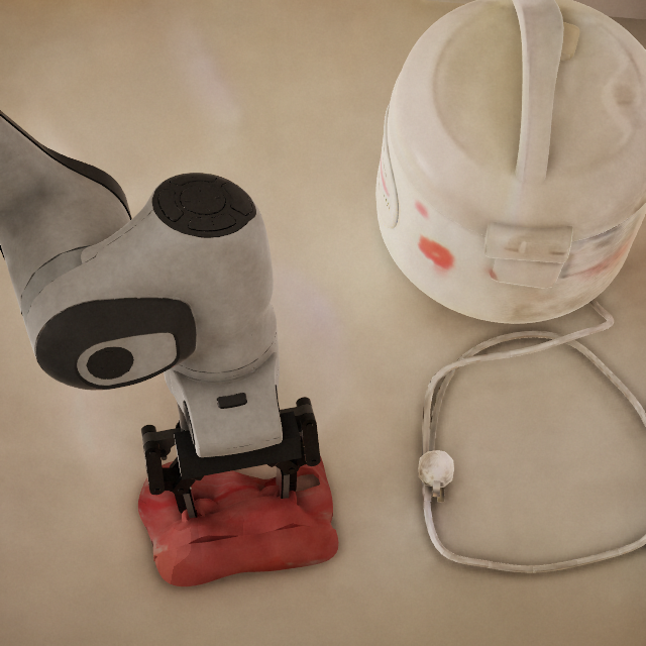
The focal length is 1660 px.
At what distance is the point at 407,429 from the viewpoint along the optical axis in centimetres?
144.6

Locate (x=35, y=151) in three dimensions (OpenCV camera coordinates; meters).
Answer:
(-0.201, -0.120, 1.167)

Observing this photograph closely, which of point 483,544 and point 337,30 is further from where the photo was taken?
point 337,30

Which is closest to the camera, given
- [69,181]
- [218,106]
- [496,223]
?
[69,181]

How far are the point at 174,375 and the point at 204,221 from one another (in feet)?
0.48

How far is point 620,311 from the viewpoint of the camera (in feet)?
4.94

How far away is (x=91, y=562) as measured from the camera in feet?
4.54

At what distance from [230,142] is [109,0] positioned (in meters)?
0.20

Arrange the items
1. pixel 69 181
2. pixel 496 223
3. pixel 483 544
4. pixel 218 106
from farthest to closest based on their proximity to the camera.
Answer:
pixel 218 106 > pixel 483 544 > pixel 496 223 > pixel 69 181

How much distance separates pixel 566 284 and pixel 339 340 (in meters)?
0.21

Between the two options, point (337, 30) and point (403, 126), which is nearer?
point (403, 126)

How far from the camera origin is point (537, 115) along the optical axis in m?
1.30

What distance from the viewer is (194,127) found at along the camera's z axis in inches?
61.97

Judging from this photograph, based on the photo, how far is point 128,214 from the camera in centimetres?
122.9

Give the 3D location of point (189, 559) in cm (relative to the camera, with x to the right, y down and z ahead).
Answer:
(-10.9, 19.3, 135.5)

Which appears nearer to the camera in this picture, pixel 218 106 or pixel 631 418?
pixel 631 418

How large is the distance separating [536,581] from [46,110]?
0.64 meters

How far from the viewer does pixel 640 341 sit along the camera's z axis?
4.898 ft

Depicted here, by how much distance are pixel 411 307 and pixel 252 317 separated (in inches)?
13.73

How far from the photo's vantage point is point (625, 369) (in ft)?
4.86

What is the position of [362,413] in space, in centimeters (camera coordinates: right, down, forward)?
(3.5, 7.9, 145.1)

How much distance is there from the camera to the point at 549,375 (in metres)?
1.47

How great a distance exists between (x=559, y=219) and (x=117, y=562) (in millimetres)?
460
